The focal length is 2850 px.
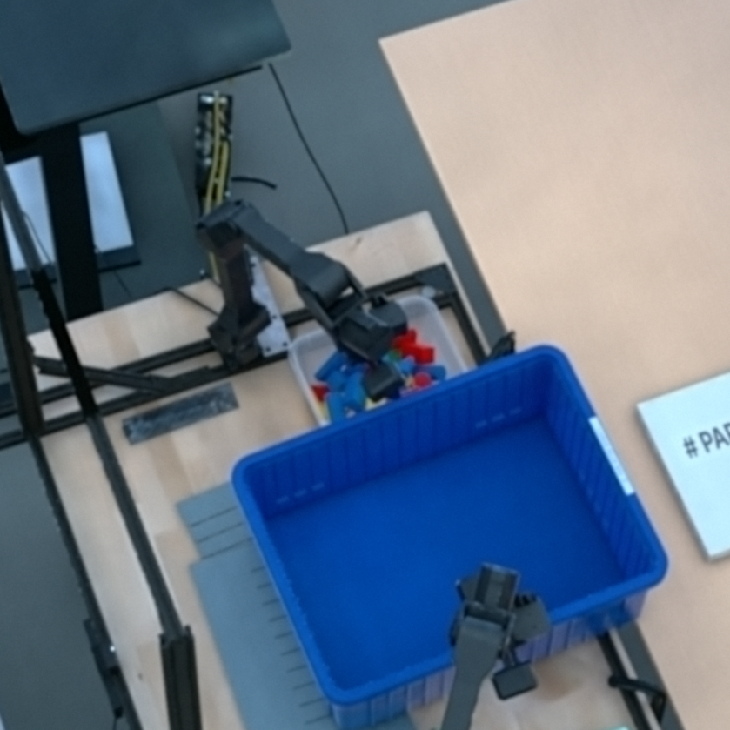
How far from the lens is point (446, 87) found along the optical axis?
501.6 cm

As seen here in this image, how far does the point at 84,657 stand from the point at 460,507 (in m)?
1.059

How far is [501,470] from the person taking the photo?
4.635 meters

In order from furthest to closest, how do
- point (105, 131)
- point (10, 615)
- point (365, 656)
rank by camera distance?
point (105, 131)
point (10, 615)
point (365, 656)

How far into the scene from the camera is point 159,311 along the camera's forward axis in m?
4.790

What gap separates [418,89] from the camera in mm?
5014

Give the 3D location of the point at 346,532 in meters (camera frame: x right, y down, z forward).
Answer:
(-0.029, 0.270, 4.588)

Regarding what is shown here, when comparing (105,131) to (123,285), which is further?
(105,131)

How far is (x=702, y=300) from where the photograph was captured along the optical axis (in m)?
4.824

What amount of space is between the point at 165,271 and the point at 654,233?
1170 millimetres

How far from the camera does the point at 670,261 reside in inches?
191.28

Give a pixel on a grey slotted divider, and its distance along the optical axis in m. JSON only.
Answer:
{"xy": [244, 635], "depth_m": 4.511}

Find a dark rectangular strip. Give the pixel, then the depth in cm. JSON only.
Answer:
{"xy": [157, 421], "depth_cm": 467.8}

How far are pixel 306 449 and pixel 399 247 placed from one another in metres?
0.545

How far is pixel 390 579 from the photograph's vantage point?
4551 mm

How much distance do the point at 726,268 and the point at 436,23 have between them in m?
0.696

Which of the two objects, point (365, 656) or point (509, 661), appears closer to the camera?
point (509, 661)

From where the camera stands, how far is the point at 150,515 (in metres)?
4.612

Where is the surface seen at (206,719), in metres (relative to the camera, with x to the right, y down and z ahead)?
(-0.247, 0.554, 4.449)
